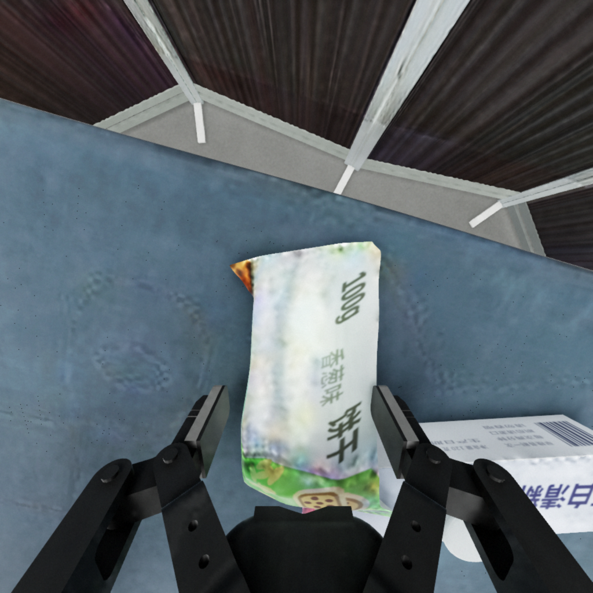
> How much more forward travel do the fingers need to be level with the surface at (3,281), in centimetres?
About 4.8 centimetres
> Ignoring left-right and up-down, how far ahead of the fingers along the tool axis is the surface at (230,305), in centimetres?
About 4.5 centimetres
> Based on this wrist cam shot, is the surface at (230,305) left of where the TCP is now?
Yes
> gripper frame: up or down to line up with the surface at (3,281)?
Up
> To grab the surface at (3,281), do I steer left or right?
Left
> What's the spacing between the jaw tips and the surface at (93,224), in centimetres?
About 18.7 centimetres
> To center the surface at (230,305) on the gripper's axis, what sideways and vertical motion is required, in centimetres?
Left: 5.2 centimetres / up: 4.0 centimetres
